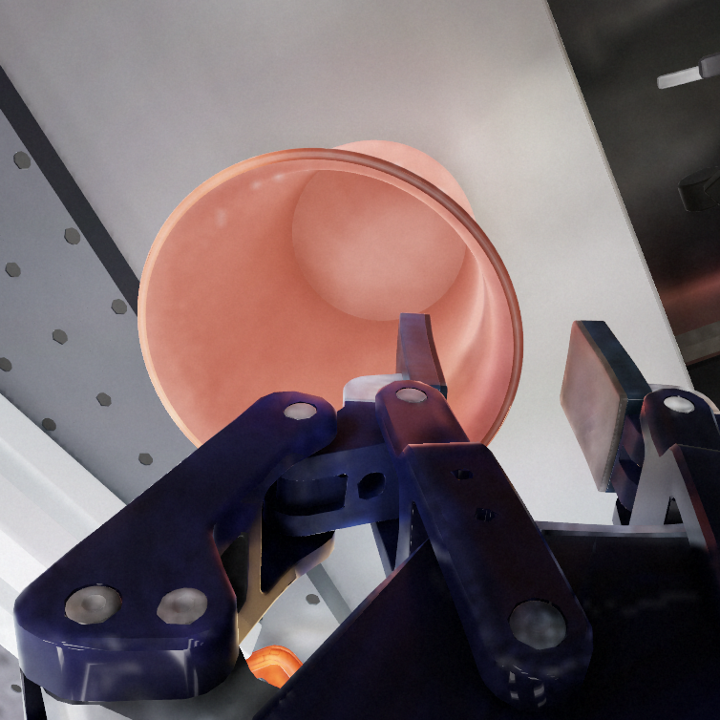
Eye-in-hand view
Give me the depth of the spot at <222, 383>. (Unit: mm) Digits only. 180
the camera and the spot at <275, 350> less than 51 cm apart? Yes
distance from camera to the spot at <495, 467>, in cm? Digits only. 9.9
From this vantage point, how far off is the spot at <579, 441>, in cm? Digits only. 16.0
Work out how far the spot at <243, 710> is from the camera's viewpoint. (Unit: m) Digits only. 0.078
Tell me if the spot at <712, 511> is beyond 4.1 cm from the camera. Yes
